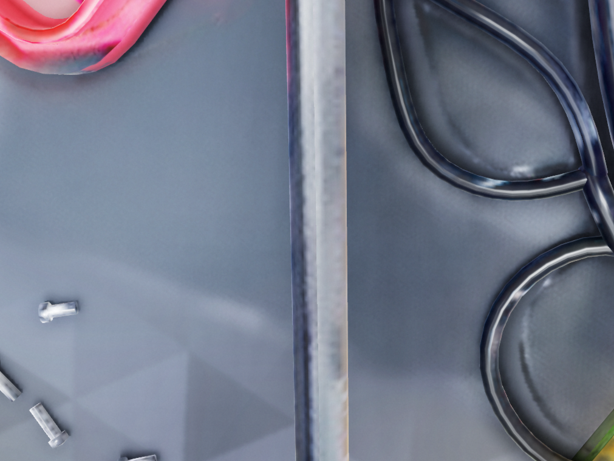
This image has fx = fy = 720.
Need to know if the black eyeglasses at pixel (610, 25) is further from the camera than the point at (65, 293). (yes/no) no
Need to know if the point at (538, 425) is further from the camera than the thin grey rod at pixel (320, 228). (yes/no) yes
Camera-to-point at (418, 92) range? roughly 164 millimeters
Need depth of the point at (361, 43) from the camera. roughly 163 millimeters
